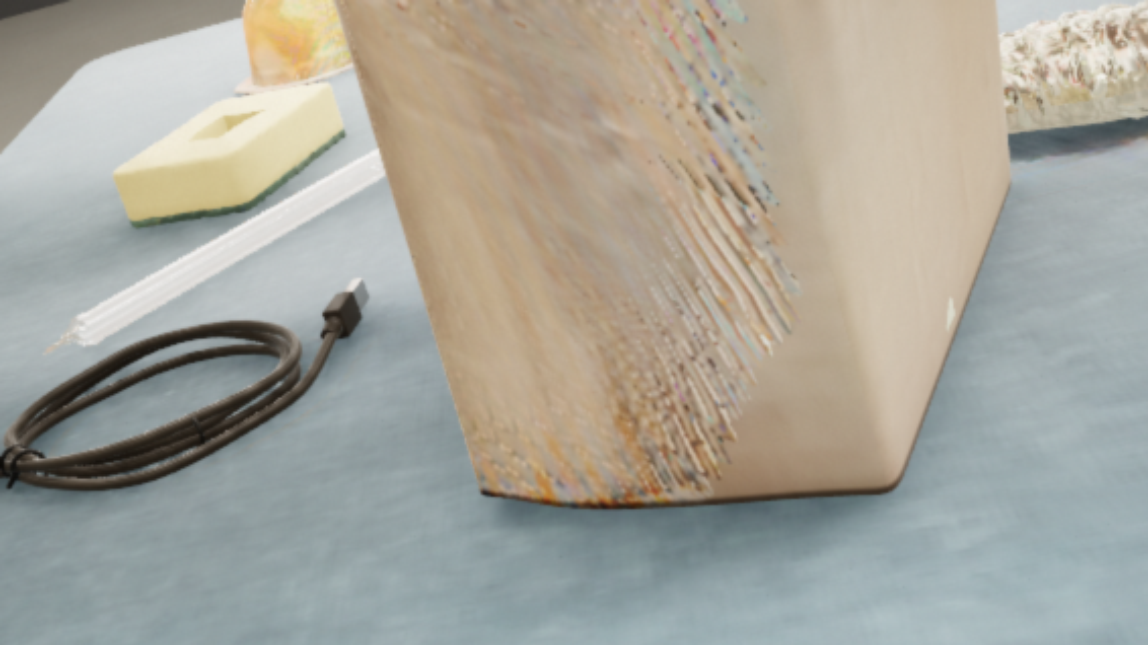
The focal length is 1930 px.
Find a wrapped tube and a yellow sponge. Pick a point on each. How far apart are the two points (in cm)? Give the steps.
Wrapped tube: pixel (232, 250), depth ≈ 82.5 cm
Yellow sponge: pixel (240, 161), depth ≈ 90.3 cm
Difference in the image plane ≈ 5.0 cm
Depth difference = 90.3 - 82.5 = 7.8 cm
Total distance = sqrt(difference in the image plane^2 + depth difference^2) = sqrt(5.0^2 + 7.8^2) = 9.3 cm
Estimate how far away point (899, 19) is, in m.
0.524
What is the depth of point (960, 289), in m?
0.583
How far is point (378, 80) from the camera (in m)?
0.485
